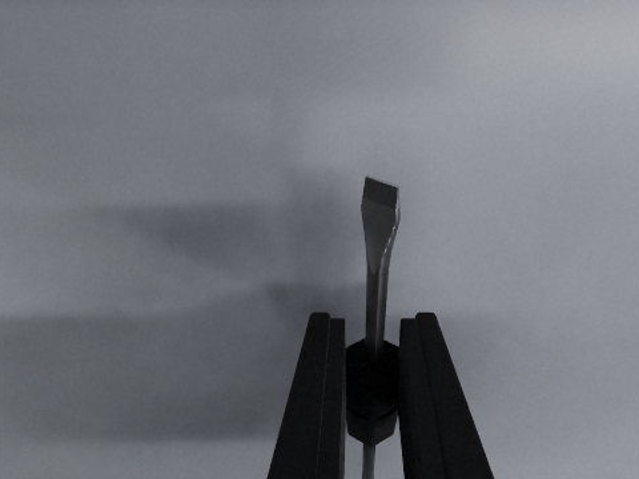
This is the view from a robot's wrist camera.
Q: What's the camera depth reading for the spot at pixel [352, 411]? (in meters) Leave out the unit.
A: 0.103
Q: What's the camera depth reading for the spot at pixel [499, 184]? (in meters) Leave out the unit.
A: 0.091
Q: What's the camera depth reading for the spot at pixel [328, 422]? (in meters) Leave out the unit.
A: 0.070
